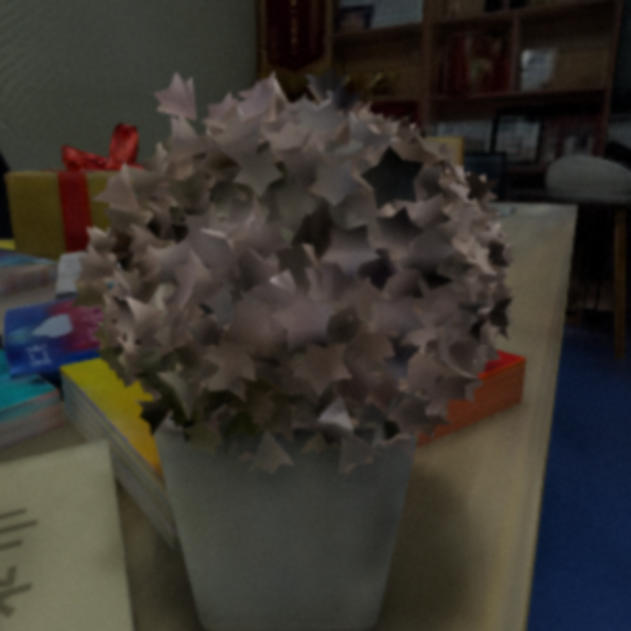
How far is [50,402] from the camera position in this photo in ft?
0.940

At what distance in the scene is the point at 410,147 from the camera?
0.134 m

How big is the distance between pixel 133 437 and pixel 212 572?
0.290 ft

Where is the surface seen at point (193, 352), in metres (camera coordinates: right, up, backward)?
(-0.028, -0.008, -0.121)

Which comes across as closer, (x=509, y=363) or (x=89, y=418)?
(x=89, y=418)

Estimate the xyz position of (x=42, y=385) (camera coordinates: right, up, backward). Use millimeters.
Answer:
(-156, -38, -294)

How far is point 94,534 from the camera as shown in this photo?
0.635 feet

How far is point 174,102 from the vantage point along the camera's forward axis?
13.8 centimetres

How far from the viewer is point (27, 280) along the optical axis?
56.5 cm

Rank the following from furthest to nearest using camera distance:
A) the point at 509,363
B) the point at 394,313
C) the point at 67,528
1. the point at 509,363
2. the point at 67,528
3. the point at 394,313

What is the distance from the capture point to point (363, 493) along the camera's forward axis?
0.504ft

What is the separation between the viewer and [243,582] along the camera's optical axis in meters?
0.165

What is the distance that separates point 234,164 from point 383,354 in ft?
0.191

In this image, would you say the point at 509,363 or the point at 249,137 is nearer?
the point at 249,137

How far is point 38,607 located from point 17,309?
32.7 centimetres

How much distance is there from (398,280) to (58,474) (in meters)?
0.183

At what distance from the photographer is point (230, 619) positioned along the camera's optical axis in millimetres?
171
